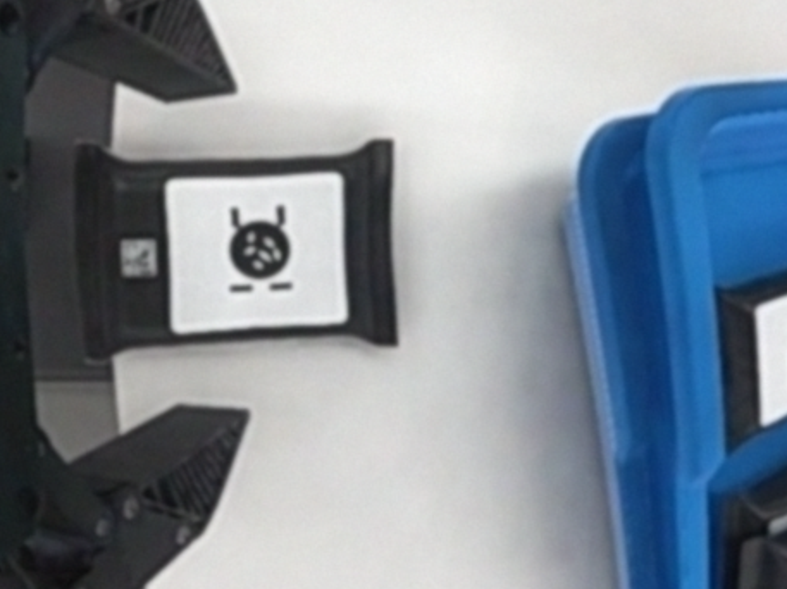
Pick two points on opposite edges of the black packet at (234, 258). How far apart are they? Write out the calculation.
Physical span ~ 6.9 cm
Edges: (232, 156), (237, 344)
Apparent span = sqrt((237 - 232)**2 + (344 - 156)**2) = 188 px
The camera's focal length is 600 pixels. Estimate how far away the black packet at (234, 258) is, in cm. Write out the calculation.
Distance = focal length * physical span / apparent span = 600 * 6.9 / 188 = 22.0 cm
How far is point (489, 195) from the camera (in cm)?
26.5
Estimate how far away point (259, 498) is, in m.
0.241
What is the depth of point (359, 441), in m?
0.253
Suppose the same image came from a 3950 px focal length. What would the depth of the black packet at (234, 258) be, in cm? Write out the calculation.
Distance = focal length * physical span / apparent span = 3950 * 6.9 / 188 = 145.0 cm
